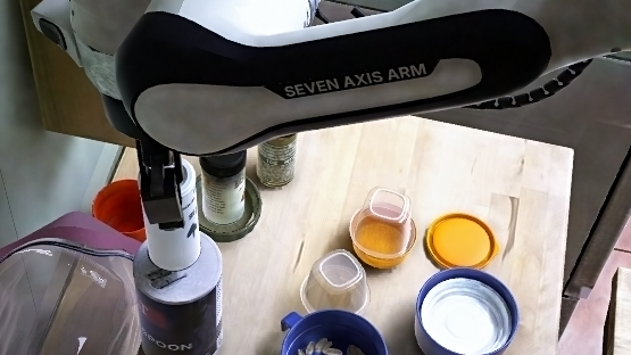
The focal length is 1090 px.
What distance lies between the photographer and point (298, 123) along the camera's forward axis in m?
0.633

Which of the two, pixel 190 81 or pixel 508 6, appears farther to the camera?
pixel 190 81

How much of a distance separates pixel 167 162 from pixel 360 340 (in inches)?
14.85

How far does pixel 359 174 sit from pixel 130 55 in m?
0.678

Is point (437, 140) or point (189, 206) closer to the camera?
point (189, 206)

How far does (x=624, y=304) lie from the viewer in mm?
1257

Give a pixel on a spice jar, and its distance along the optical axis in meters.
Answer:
(275,155), 1.219 meters

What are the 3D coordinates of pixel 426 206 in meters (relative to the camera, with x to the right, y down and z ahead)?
(0.130, 0.034, 1.266)

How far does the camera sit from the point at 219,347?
113.9cm

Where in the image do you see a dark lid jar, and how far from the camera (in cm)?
(229, 201), 118.1 cm

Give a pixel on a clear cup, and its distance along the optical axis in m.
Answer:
(388, 217), 1.155 m

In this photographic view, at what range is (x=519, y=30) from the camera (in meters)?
0.566

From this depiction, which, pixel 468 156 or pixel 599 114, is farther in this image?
pixel 599 114

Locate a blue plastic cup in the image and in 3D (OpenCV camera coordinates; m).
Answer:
(367, 340), at (0.054, 0.168, 1.124)

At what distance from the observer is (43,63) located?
982mm

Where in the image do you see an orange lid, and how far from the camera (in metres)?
(480,245), 1.229 metres

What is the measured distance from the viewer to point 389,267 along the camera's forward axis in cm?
121.2

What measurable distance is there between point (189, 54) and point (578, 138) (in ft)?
3.636

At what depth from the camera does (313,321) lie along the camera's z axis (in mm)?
1122

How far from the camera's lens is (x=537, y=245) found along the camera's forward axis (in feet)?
4.077

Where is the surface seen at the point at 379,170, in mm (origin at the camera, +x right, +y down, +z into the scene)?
(76, -9, 1295)

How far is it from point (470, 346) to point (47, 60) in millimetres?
514
